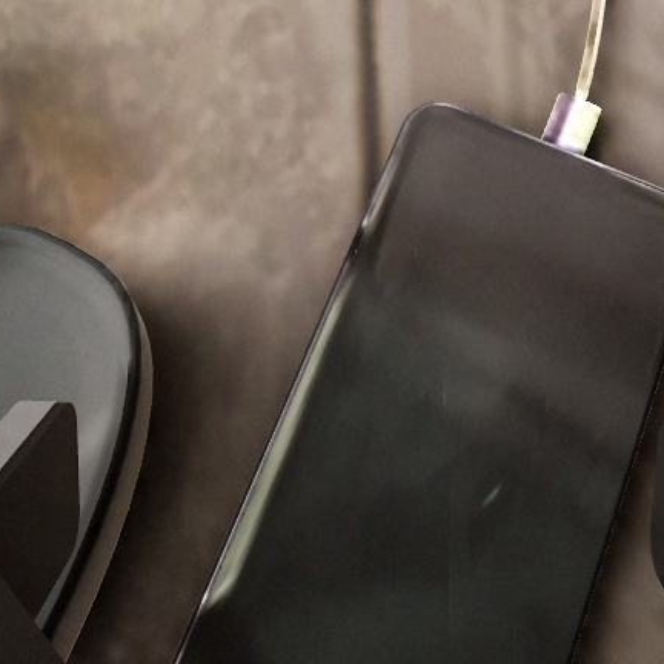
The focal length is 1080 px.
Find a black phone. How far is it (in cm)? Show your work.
Position in the image: (423, 348)
Edges: (293, 376), (620, 506)
Span in the image = sqrt((620 - 293)^2 + (506 - 376)^2) = 352 px
Real span ≈ 7.1 cm
Depth = focal length * real span / span in the image = 1080 * 7.1 / 352 = 21.8 cm
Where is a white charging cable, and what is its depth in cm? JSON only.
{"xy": [571, 109], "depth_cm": 24.7}
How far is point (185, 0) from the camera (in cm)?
25.7
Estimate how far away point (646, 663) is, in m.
0.217
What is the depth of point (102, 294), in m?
0.205
